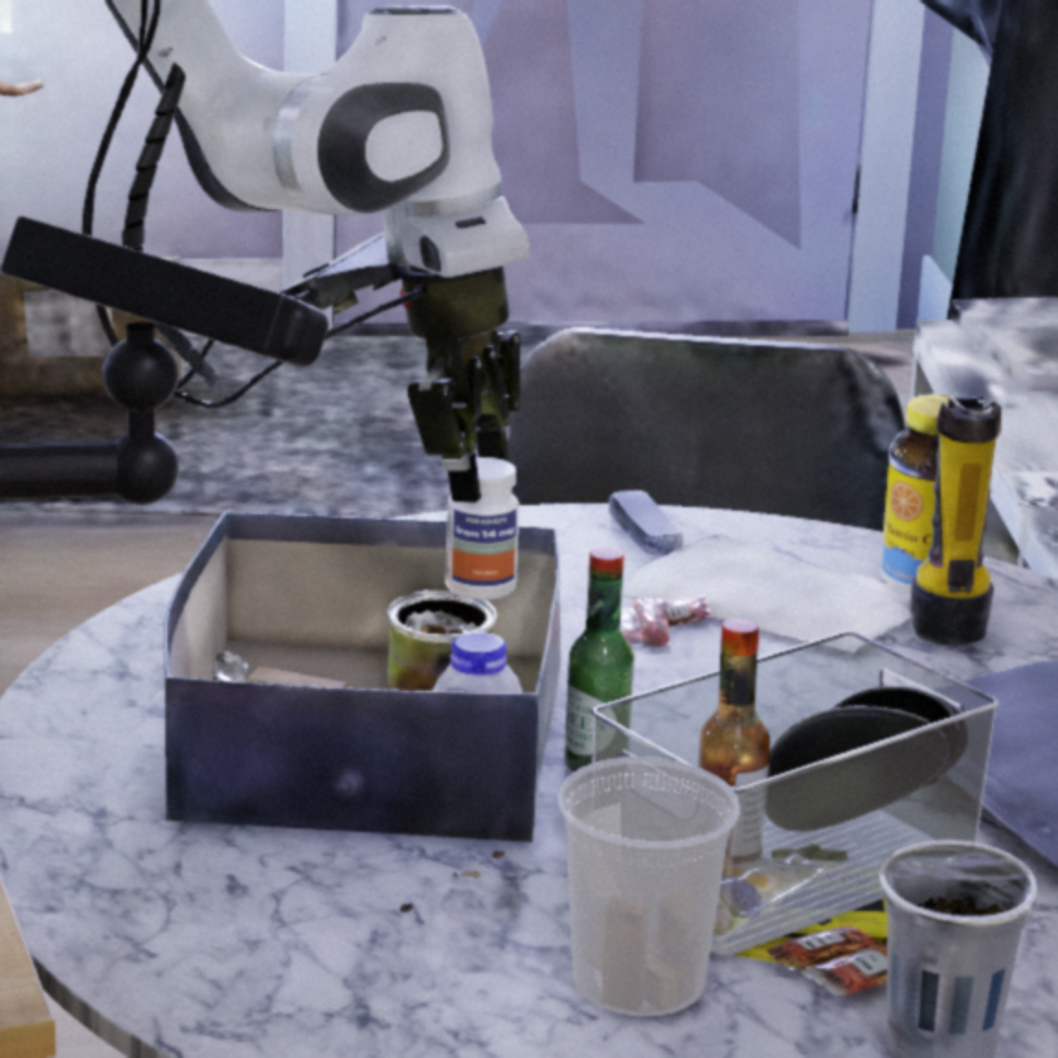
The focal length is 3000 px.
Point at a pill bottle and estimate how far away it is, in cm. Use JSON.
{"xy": [469, 546], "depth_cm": 219.5}
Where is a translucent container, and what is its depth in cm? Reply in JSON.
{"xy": [645, 891], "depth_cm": 189.6}
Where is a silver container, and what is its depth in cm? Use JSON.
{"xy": [961, 963], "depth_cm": 183.8}
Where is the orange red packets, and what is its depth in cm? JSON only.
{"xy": [860, 968], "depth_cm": 198.1}
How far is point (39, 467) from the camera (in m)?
1.49
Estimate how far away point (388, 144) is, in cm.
202.3
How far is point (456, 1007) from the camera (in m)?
1.95
